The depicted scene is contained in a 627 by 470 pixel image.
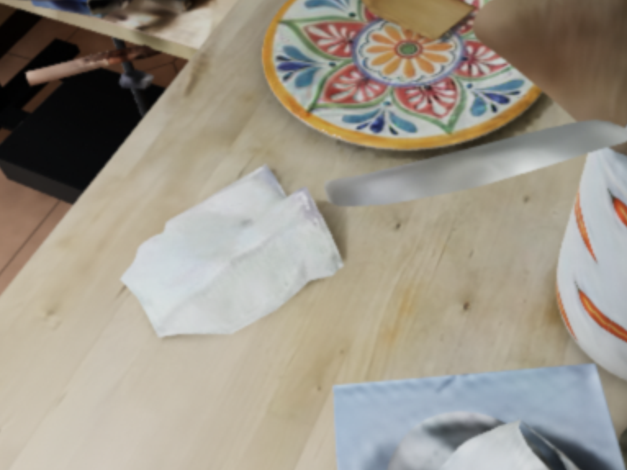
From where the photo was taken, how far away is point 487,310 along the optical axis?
495 mm

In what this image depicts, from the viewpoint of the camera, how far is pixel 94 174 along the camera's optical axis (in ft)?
5.289

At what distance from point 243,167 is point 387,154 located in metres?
0.120

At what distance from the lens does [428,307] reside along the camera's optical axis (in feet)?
1.647

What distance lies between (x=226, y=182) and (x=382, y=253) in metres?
0.145

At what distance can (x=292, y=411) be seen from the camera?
1.541ft

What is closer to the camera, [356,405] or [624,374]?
[356,405]

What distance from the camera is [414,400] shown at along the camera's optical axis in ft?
1.061

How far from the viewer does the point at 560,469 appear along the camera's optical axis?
296mm

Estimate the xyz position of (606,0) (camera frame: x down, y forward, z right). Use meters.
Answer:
(-0.090, 0.265, 0.113)

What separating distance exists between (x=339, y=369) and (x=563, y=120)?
289 millimetres

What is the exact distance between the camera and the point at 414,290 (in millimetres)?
511

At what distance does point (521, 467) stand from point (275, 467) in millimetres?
244

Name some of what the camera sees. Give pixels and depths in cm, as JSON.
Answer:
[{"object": "crumpled white napkin", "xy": [251, 269], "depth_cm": 52.1}, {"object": "colorful patterned plate", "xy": [367, 58], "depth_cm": 65.1}]

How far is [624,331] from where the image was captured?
40.9cm

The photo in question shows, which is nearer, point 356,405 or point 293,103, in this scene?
point 356,405

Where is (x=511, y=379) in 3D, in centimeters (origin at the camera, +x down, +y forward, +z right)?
(6.5, 32.1, 9.0)
